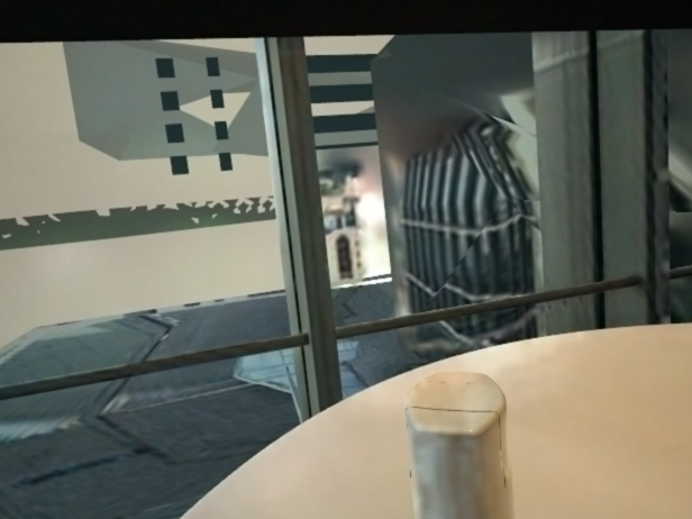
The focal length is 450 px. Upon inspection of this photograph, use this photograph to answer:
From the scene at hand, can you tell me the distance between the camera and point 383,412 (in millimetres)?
392

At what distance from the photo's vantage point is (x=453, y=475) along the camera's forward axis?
4.73 inches

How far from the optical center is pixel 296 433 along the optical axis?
0.373 metres

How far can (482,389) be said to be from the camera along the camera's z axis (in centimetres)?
14.3

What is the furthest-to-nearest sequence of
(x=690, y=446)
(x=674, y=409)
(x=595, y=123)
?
(x=595, y=123), (x=674, y=409), (x=690, y=446)

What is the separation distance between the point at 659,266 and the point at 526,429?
1.238 m

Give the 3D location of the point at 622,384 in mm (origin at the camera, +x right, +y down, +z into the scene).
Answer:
(244, 110, 396)

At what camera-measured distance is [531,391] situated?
0.402 meters

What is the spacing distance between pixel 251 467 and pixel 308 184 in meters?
0.776

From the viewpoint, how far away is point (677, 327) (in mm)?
527

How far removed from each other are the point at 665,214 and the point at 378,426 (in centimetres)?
130.5

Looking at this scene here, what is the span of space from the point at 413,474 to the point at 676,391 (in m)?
0.356

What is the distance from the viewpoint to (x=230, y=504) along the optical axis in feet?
0.942

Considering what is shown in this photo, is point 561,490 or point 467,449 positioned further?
point 561,490

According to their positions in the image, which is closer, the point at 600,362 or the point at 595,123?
the point at 600,362

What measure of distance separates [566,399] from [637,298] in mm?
1202

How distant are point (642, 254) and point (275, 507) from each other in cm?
140.1

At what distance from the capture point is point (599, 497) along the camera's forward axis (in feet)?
0.850

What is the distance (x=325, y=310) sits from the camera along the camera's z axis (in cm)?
107.3

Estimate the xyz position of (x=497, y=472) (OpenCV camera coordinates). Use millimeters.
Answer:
(42, 59, 124)

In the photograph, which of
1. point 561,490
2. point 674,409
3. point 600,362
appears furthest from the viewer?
point 600,362

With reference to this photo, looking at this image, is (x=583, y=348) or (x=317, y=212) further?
(x=317, y=212)

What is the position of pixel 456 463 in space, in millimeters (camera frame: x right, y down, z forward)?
(29, 54, 119)
